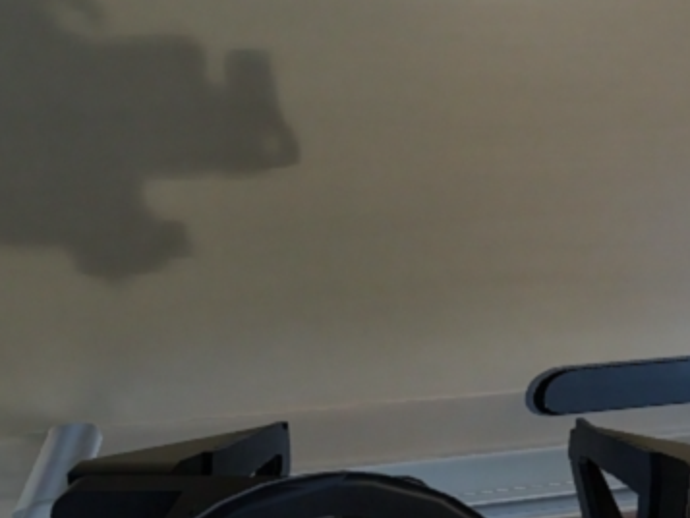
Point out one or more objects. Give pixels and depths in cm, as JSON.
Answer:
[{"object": "black cable grommet cover", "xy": [607, 379], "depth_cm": 54.2}]

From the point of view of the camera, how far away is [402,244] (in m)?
0.45

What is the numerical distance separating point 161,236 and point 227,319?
8.3 cm

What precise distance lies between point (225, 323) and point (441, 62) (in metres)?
0.25

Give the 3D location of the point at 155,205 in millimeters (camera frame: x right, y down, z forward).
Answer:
(-123, -34, 431)

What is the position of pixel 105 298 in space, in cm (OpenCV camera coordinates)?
(-17.0, 3.0, 47.0)

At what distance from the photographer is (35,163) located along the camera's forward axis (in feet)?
1.35

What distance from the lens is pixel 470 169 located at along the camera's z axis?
422 mm

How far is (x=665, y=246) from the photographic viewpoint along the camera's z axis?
463 mm

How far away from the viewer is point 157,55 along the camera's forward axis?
37.8 cm

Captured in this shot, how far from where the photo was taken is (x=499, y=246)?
0.46m

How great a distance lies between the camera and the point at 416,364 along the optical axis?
0.52 m

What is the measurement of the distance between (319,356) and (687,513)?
41.1cm

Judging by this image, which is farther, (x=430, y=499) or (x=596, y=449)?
(x=596, y=449)

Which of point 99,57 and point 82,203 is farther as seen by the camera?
point 82,203

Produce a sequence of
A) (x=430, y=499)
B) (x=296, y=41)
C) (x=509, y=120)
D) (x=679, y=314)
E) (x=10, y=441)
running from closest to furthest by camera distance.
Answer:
(x=430, y=499) → (x=296, y=41) → (x=509, y=120) → (x=679, y=314) → (x=10, y=441)

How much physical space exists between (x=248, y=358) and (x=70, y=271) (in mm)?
142

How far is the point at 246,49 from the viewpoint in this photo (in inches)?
14.84
